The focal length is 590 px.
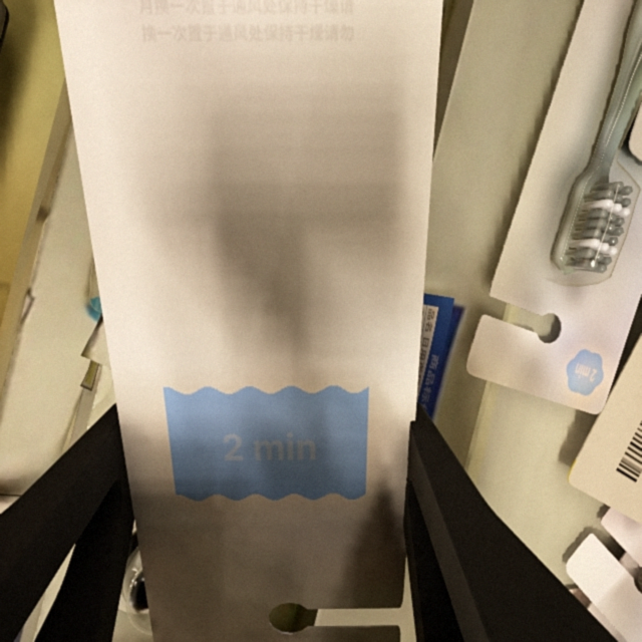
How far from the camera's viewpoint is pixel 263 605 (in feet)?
0.419

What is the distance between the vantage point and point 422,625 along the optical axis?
0.104 meters

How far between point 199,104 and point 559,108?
12.6 cm

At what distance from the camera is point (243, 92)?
0.088 meters

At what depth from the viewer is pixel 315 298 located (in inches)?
3.98

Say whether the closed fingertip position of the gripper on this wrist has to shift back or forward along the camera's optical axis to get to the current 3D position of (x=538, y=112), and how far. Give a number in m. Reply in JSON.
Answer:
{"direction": "forward", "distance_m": 0.060}

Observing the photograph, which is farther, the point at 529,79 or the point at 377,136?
the point at 529,79

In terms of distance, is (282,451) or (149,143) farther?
(282,451)

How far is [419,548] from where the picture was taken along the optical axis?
109 mm

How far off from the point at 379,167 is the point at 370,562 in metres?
0.081

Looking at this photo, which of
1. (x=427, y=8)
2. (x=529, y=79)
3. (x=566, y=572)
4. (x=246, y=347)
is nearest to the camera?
(x=427, y=8)

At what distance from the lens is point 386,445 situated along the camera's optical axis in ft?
0.369

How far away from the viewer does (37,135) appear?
3.827ft

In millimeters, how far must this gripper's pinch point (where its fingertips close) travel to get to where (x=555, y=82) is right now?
136

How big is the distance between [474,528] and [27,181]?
4.189ft

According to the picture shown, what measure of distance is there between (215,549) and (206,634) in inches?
0.96

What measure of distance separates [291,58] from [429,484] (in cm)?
6.8

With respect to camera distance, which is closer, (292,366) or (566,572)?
(292,366)

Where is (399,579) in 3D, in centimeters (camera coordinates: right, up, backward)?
(1.7, -5.5, -12.5)

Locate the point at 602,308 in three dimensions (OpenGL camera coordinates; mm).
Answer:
(89, 4, -187)

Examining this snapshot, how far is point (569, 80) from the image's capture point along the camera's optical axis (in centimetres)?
17.4

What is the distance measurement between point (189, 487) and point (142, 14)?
82 mm

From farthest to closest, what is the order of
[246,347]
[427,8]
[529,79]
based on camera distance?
[529,79] > [246,347] > [427,8]

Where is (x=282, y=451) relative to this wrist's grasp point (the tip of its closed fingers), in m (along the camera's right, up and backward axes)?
(0.003, -0.004, 0.010)

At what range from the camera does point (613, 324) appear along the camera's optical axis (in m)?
0.190

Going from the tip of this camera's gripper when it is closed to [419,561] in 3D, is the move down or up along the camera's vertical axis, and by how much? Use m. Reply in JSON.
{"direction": "down", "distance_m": 0.023}

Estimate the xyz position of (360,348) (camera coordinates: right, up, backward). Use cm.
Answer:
(0.7, -0.5, -10.5)
